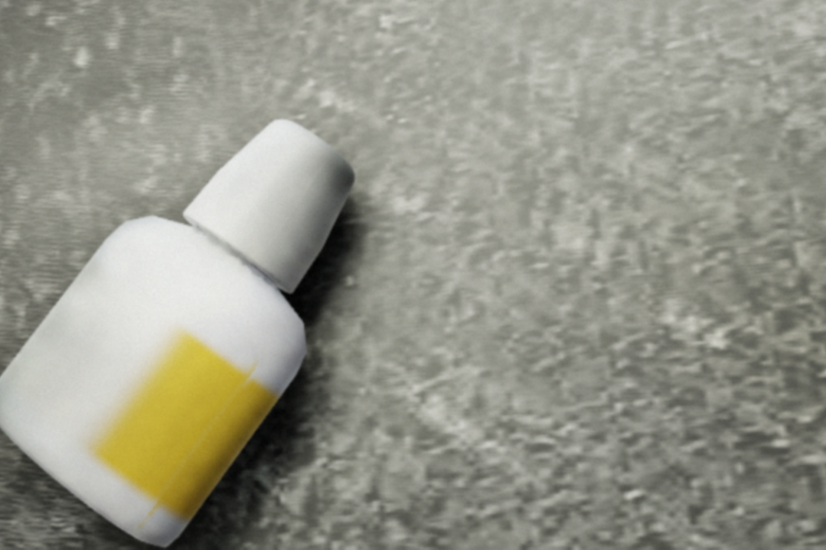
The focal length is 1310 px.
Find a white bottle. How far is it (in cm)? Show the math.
Pixel: (130, 436)
Opposite edges: (58, 301), (246, 441)
Apparent size = sqrt((246 - 58)**2 + (441 - 301)**2) = 234 px
True size ~ 3.9 cm
Depth = focal length * true size / apparent size = 1310 * 3.9 / 234 = 21.8 cm
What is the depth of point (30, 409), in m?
0.207
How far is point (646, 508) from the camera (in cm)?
20.5
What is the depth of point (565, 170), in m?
0.225
